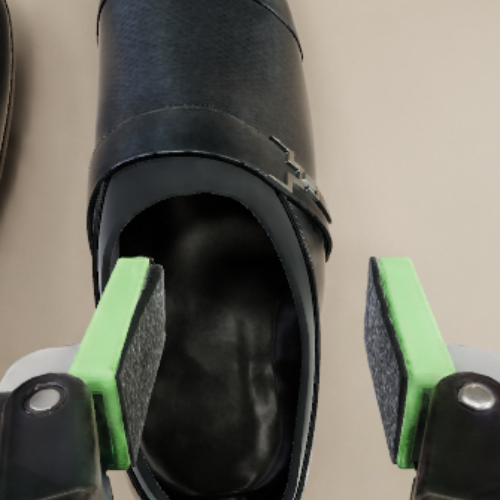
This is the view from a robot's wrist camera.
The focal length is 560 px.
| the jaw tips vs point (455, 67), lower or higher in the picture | lower |
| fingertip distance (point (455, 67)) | 20cm |
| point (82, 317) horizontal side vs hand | left |
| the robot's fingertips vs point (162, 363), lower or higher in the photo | higher |
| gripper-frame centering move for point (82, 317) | left by 8cm, then down by 8cm |
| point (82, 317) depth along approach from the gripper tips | 10cm |
